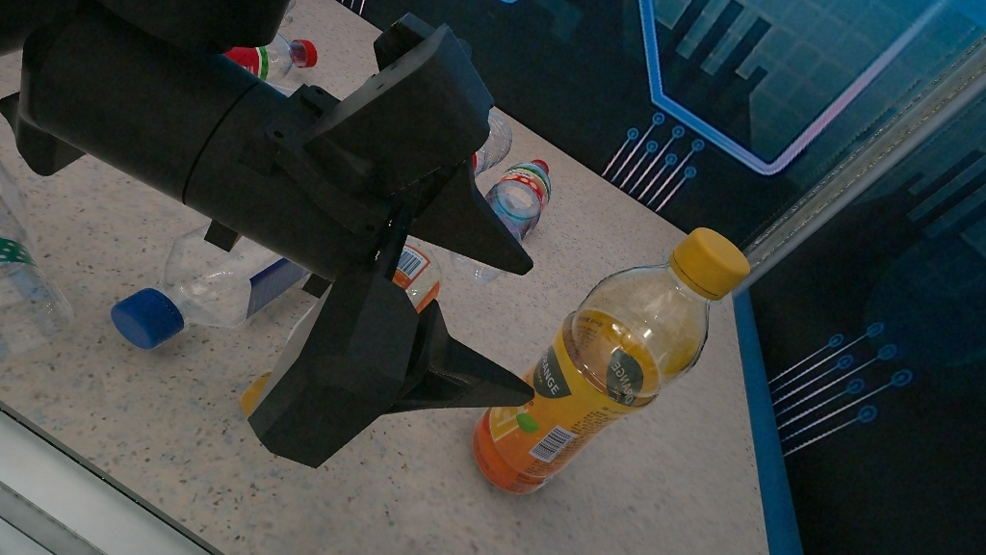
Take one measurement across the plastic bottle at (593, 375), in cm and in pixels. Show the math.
Physical span ≈ 5.4 cm
Edges: (554, 336), (631, 413)
Span in the image = √((631 - 554)² + (413 - 336)²) = 109 px
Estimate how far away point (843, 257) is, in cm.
57.3
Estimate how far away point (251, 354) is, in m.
0.285
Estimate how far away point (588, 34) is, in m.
0.676
